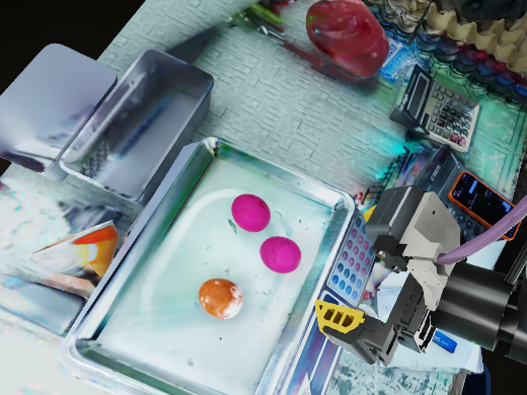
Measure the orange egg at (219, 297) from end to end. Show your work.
True size ≈ 5.1 cm
Endpoints: (199, 287), (241, 308)
Size in pixels = √((241 − 199)² + (308 − 287)²) = 47 px
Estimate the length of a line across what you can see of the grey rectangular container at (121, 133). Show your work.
True size ≈ 26.8 cm
Endpoints: (100, 187), (181, 60)
Size in pixels = √((181 − 100)² + (187 − 60)²) = 151 px
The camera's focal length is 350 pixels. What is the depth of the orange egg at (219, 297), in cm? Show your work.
Distance = focal length × true size / size in pixels = 350 × 5.1 / 47 = 38.0 cm
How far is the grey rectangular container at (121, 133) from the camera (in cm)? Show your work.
Distance = focal length × true size / size in pixels = 350 × 26.8 / 151 = 62.1 cm
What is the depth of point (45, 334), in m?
0.53
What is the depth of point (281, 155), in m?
0.69
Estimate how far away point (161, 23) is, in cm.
73.0
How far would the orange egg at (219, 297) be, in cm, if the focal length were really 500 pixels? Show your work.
Distance = focal length × true size / size in pixels = 500 × 5.1 / 47 = 54.3 cm
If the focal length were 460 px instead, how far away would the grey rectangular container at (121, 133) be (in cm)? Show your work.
Distance = focal length × true size / size in pixels = 460 × 26.8 / 151 = 81.6 cm
